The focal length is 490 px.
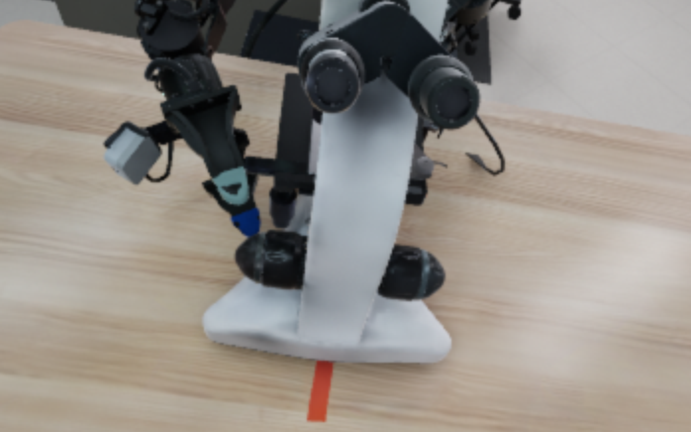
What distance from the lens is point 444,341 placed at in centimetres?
52.0

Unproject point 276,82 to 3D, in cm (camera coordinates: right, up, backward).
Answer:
(-10.6, 19.9, -77.9)

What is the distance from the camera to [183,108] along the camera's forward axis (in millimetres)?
400

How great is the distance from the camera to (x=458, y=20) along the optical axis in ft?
2.292

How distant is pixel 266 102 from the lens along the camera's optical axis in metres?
0.752

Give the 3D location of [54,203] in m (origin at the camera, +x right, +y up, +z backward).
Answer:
(-0.356, 0.012, -0.603)

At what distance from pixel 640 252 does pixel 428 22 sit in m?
0.518

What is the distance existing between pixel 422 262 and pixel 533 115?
1.569 feet

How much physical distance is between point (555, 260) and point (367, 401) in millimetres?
327

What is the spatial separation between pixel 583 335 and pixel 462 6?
1.427 ft

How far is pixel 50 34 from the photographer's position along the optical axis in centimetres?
77.0

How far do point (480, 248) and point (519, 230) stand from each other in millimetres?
70

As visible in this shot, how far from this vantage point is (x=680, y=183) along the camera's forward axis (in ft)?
2.548

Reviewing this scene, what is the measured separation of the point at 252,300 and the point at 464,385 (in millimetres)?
257

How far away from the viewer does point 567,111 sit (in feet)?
6.479

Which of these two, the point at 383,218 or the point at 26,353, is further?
the point at 26,353

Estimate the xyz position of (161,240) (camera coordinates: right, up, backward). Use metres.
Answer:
(-0.223, -0.033, -0.593)

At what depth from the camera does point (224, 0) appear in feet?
1.733

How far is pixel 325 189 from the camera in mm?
366
